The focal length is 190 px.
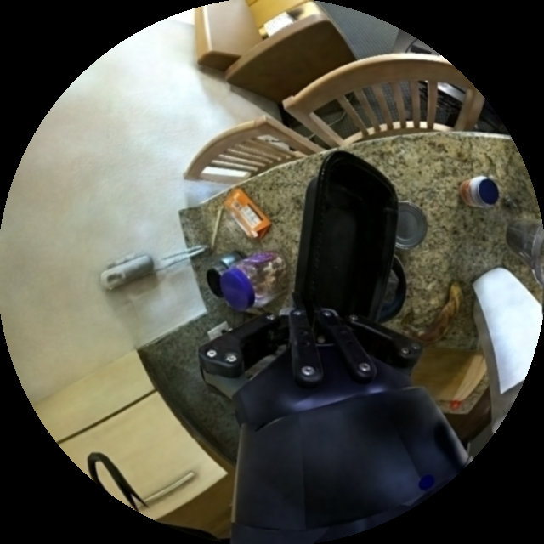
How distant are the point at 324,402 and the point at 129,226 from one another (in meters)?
0.77

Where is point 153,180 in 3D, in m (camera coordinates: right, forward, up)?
(-0.477, 0.597, 0.367)

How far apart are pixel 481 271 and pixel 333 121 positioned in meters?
1.39

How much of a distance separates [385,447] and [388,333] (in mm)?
91

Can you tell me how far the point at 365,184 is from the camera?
0.582 feet

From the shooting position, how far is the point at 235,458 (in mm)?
877

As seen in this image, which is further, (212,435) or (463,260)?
(212,435)

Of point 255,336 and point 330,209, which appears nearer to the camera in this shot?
point 255,336

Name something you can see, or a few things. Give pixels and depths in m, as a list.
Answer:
- clear jar [271,269]: 0.498 m
- wooden chair [320,93]: 0.261 m
- orange snack package [247,209]: 0.559 m

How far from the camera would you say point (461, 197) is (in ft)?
0.70

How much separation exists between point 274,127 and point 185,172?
1.416ft

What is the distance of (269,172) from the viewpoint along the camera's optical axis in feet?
1.59

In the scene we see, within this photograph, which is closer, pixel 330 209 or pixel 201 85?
pixel 330 209

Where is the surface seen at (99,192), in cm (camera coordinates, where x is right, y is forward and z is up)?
(-62.0, 43.9, 28.6)

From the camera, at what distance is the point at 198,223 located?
75.5 cm

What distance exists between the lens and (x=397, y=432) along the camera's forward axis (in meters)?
0.02

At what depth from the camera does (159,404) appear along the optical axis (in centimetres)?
33.3

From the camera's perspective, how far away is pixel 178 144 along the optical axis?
651 millimetres
